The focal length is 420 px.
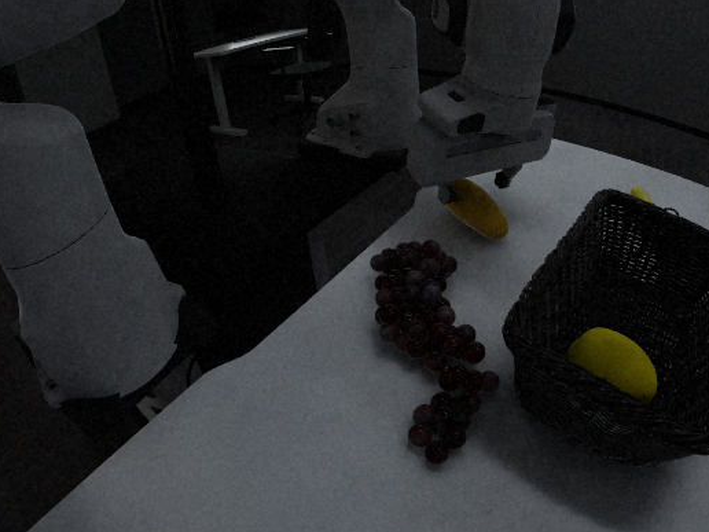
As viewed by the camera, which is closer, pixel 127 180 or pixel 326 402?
pixel 326 402

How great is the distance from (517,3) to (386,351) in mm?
345

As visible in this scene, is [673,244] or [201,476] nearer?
[201,476]

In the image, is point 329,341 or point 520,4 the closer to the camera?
point 520,4

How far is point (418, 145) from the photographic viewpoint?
1.420 ft

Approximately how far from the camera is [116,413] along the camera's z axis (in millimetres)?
308

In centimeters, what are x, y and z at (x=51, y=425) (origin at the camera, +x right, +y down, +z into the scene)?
(-108.8, 56.4, 113.7)

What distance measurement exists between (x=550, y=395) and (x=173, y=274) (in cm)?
43.5

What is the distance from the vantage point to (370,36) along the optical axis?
0.56 meters

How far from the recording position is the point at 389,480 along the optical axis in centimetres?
28.3

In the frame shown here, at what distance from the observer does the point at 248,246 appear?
518mm

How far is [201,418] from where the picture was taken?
337mm

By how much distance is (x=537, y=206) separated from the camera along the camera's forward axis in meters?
0.58

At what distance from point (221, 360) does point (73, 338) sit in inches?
14.80

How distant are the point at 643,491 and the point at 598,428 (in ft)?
0.28

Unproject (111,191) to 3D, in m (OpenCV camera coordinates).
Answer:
(-0.502, -0.158, 0.754)

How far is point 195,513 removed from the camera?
26.5 cm
